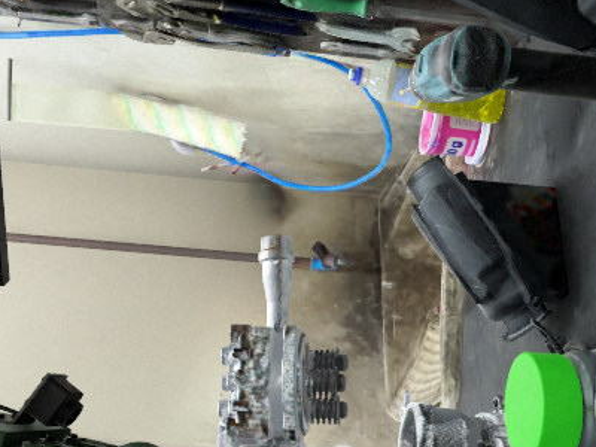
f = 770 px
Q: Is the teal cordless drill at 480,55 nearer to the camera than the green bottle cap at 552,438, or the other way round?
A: The green bottle cap
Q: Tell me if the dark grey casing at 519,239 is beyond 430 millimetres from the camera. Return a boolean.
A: True
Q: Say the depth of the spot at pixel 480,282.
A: 77.2 centimetres
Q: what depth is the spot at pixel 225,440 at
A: 42.9 centimetres
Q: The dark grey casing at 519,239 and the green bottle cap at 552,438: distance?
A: 54.0 centimetres
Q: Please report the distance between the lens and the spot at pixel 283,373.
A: 41.4 centimetres
